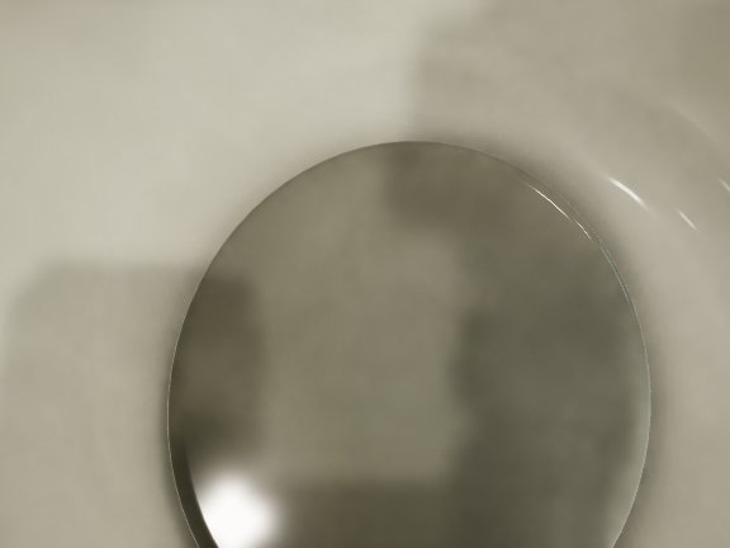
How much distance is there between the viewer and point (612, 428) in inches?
5.16

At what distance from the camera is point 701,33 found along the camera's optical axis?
15.3cm

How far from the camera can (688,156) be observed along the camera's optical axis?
0.15 m

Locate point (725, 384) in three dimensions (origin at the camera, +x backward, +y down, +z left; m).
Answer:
(-0.141, 0.017, -0.056)

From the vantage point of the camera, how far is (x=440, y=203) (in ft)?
0.44

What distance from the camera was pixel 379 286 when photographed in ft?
0.44

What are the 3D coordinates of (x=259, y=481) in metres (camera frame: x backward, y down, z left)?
(-0.133, 0.030, 0.015)

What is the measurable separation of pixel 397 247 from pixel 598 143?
3.9 centimetres

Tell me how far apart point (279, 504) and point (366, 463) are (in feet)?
0.05

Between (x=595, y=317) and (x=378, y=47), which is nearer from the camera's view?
(x=595, y=317)

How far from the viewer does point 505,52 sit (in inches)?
6.02

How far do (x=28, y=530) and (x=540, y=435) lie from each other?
0.08 metres

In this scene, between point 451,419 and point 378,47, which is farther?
point 378,47

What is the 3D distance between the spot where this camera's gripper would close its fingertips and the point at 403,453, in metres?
0.04

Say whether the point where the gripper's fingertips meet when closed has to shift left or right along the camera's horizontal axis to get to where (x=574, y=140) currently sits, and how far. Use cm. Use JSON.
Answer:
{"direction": "right", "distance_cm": 3.0}

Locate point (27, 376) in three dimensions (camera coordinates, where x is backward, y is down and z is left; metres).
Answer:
(-0.149, 0.017, 0.055)

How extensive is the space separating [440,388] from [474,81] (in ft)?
0.17

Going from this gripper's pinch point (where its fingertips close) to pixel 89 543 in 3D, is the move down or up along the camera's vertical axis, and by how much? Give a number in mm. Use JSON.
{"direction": "down", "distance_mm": 18}

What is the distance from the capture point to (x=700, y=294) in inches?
5.61

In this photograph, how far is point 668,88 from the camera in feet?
0.50

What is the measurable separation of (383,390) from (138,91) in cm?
6.6

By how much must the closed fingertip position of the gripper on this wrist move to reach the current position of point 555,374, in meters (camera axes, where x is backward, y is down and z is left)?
(-0.040, -0.010, -0.024)

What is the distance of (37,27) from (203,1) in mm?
29

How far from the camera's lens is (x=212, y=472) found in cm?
13.4
